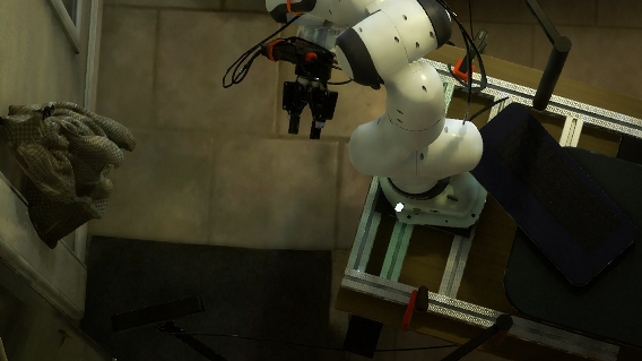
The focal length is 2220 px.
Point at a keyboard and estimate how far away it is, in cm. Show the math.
Position in the image: (562, 199)
Endpoints: (484, 125), (610, 262)
Size in the image = sqrt((610 - 484)^2 + (262 - 125)^2) = 186 px
Actual size: about 36.9 cm
Distance = focal length * actual size / size in the image = 2220 * 36.9 / 186 = 440.4 cm
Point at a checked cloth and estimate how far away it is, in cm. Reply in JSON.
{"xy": [62, 196], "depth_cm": 433.9}
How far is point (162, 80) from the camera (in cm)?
543.9
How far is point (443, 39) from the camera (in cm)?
400.8
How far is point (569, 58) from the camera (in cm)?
545.0
